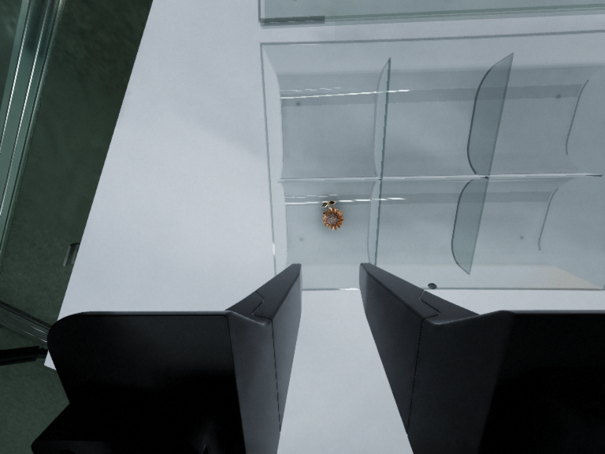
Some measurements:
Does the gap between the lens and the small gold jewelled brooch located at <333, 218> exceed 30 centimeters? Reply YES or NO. NO.
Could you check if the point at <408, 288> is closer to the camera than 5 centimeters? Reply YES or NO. NO.
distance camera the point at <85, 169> 81.0 centimeters, roughly.
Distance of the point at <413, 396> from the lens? Roughly 6.3 centimeters from the viewpoint.
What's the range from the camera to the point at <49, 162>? Estimated at 80.8 centimeters.
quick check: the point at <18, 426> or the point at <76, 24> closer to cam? That would be the point at <76, 24>.
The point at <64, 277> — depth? Roughly 93.2 centimeters from the viewpoint.
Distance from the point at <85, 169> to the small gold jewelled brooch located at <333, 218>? ~98.6 centimeters
